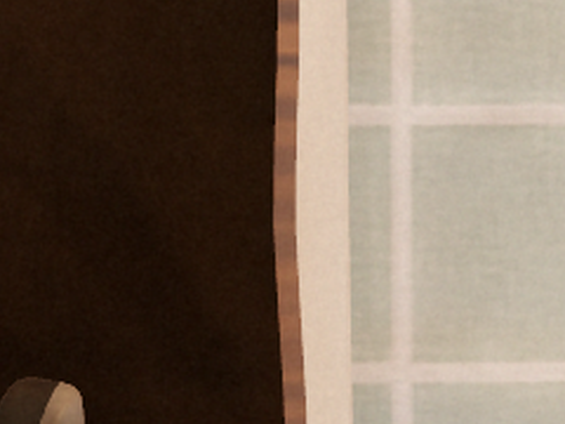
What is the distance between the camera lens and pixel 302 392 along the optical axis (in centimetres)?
13.1

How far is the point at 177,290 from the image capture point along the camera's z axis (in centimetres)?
25.5

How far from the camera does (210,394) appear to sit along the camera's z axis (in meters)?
0.254

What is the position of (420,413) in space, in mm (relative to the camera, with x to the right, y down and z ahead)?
(21, 30, 254)

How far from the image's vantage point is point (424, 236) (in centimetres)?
25.7

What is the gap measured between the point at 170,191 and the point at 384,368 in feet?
0.137

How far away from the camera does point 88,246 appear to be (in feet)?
0.841

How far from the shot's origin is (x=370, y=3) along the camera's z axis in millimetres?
258

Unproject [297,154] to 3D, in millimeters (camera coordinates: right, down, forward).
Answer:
(1, -5, 133)

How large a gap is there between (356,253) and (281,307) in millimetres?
126

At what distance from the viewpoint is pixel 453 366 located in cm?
25.4

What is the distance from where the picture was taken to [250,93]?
0.835 ft

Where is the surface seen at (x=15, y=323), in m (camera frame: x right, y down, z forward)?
(-0.040, 0.017, 0.257)

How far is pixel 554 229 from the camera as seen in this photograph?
0.836 feet
